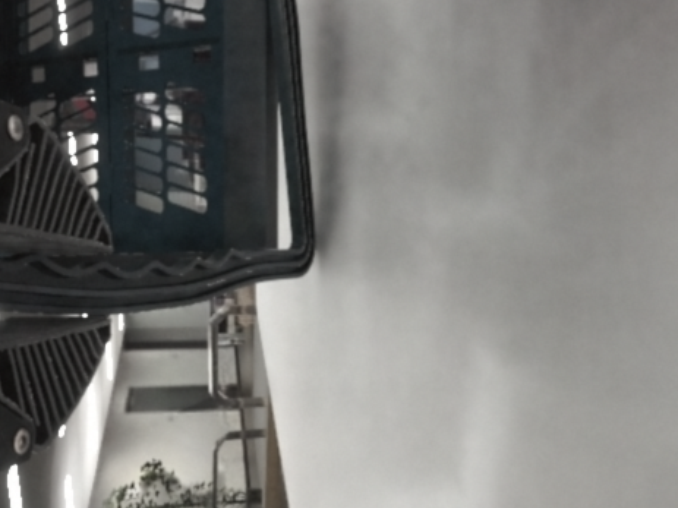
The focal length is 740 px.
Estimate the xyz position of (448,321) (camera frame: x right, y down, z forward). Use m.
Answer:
(0.021, 0.013, 0.137)

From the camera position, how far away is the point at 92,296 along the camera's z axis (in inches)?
7.51

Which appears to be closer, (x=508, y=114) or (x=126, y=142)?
(x=508, y=114)

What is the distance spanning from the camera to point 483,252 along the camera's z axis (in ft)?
0.394

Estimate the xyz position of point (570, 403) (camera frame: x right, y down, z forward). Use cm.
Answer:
(2.9, 1.9, 9.1)

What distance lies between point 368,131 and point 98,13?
0.614ft

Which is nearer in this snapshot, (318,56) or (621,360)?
(621,360)

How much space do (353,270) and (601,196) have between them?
145mm

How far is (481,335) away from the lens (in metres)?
0.121

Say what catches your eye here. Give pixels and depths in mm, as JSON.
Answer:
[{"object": "dark crate", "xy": [249, 12], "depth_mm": 299}]

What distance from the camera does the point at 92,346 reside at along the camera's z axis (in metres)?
0.189

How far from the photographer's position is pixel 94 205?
0.187 metres

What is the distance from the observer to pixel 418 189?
0.517ft

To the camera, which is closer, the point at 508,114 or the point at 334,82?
the point at 508,114

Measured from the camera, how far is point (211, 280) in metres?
0.235

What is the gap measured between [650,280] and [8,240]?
0.130 meters

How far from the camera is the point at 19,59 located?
0.359 m

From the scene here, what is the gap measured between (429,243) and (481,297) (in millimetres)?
30
